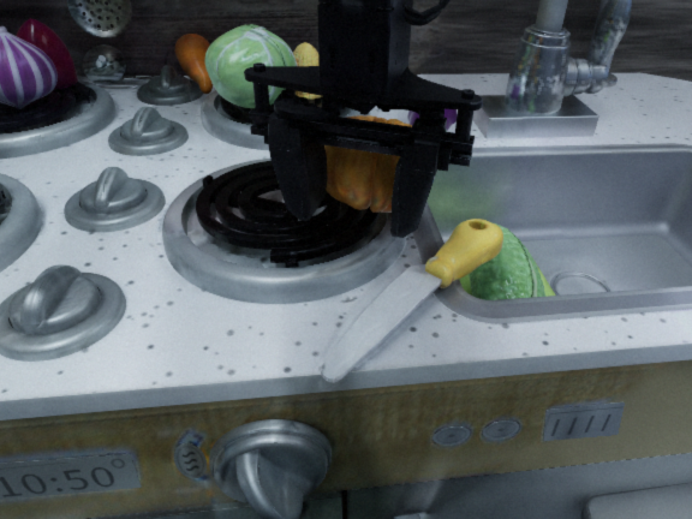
[request] what is distance of the knife at x=454, y=256 to the camera
A. 6.5cm
B. 13.0cm
C. 26.2cm
D. 3.2cm
[reply] C
[request] Which of these is closer to the viewer: the stove knob at x=102, y=194 or the steel ladle at x=109, y=70?
A. the steel ladle
B. the stove knob
[reply] B
[request] If you stretched a string from the oven knob at x=267, y=477 straight to the stove knob at x=102, y=194, how long would it be?
A. 18.0cm
B. 9.3cm
C. 34.8cm
[reply] A
[request] In this picture, how far from the camera is the faucet handle at x=618, y=22?
A. 37.8cm
B. 22.2cm
[reply] A
